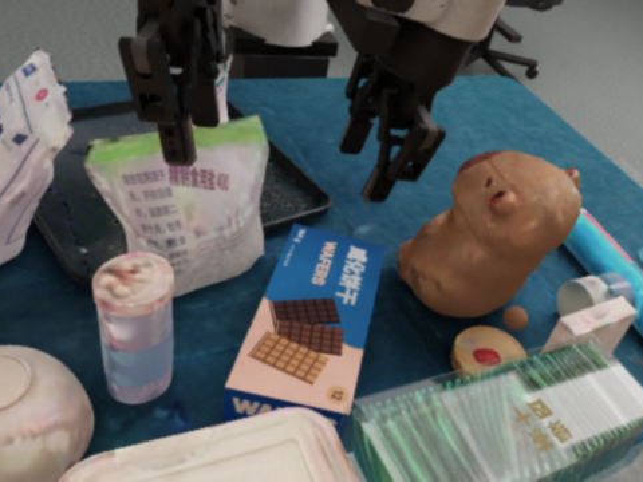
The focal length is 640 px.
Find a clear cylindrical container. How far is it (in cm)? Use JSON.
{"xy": [148, 366], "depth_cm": 48.5}
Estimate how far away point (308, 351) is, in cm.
53.4
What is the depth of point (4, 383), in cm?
43.2
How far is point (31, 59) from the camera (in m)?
0.589
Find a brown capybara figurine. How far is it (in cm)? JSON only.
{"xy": [481, 253], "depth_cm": 58.5}
